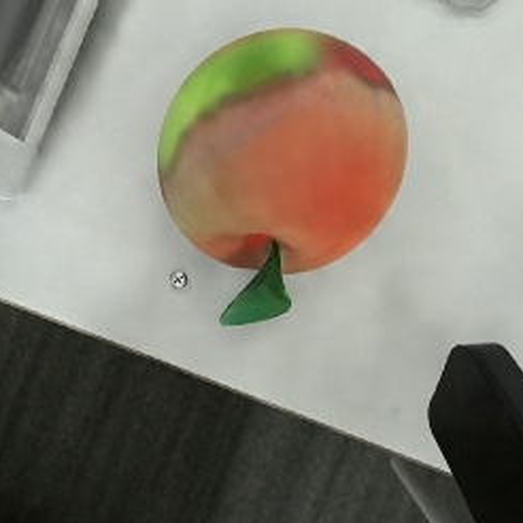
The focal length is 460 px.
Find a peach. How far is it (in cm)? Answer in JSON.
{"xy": [294, 115], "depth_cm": 11.0}
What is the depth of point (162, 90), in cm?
18.5
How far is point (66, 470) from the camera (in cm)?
98.3
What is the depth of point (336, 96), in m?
0.112
